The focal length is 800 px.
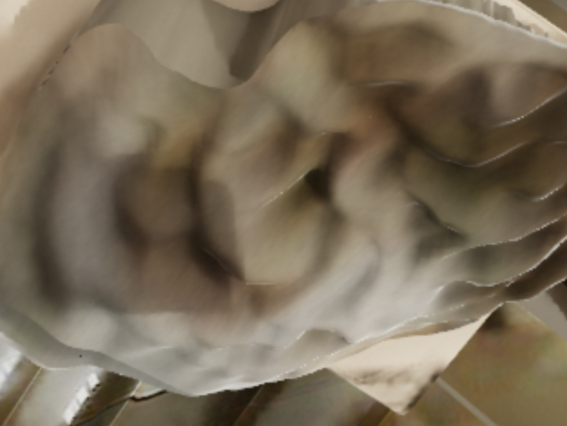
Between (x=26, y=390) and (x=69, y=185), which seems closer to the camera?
(x=69, y=185)

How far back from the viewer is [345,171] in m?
0.158

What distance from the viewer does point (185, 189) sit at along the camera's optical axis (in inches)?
6.18

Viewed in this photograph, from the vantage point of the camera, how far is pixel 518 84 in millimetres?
150

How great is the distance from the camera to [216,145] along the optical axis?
154mm

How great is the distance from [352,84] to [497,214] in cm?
4.0

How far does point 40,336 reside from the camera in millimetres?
172

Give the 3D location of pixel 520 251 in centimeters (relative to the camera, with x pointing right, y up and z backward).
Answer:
(4.8, -0.8, -17.2)

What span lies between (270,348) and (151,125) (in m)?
0.053

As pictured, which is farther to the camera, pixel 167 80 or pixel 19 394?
pixel 19 394

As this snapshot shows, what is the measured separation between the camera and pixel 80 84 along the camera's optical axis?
154 mm

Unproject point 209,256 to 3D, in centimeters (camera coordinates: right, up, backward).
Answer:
(-1.5, -0.9, -16.3)

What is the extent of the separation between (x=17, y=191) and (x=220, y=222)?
41 millimetres

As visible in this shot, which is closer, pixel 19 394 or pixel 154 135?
pixel 154 135

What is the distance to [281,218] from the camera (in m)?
0.163

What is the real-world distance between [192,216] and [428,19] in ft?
0.189

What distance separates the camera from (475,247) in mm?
172
